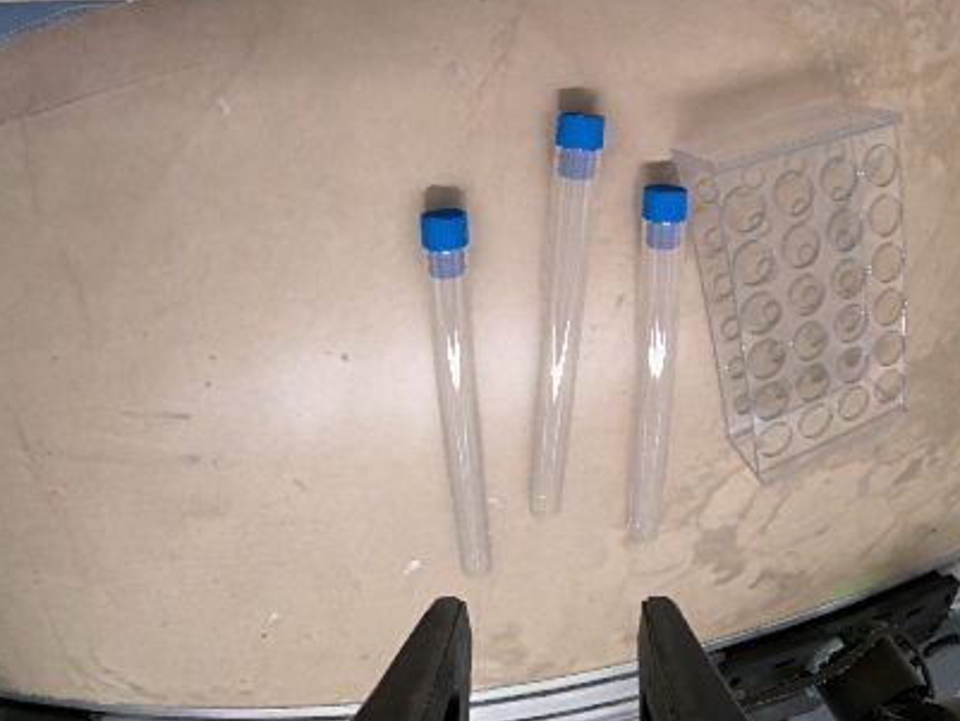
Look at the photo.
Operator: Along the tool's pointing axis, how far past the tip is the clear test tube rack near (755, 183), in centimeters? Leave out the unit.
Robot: 12.3
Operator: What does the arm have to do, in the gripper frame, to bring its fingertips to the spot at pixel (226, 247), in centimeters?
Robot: left 11.2, up 2.5, forward 12.1
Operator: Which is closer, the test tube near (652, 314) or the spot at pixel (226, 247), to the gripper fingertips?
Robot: test tube near (652, 314)
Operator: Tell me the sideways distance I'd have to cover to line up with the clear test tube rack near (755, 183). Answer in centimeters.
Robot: right 6.2
